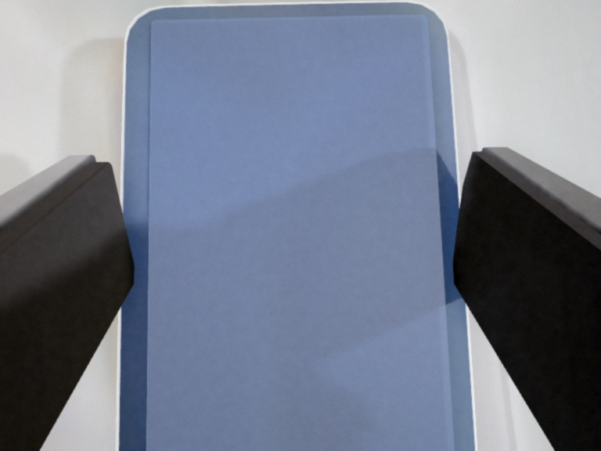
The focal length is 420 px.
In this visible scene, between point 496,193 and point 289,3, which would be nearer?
point 496,193

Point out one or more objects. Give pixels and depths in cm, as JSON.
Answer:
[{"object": "blue rectangular slab", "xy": [262, 326], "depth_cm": 7.4}]

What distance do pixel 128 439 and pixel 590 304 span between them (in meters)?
0.073

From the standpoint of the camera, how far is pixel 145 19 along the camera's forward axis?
0.081m

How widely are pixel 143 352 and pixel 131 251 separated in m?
0.018

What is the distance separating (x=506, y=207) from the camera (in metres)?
0.057

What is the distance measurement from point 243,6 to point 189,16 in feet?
0.035

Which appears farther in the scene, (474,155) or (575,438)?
(474,155)

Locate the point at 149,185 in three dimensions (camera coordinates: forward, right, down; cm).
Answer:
(7.8, -2.8, -0.7)

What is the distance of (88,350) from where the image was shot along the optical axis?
0.193ft

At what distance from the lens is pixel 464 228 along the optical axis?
7.1 cm

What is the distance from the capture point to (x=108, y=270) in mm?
66

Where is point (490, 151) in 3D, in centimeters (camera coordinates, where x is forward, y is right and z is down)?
(6.7, 3.0, -1.2)

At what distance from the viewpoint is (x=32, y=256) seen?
1.84 inches

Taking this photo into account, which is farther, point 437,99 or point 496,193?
point 437,99

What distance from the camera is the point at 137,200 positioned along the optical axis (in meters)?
0.078

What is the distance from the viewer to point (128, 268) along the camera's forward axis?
7.4 cm
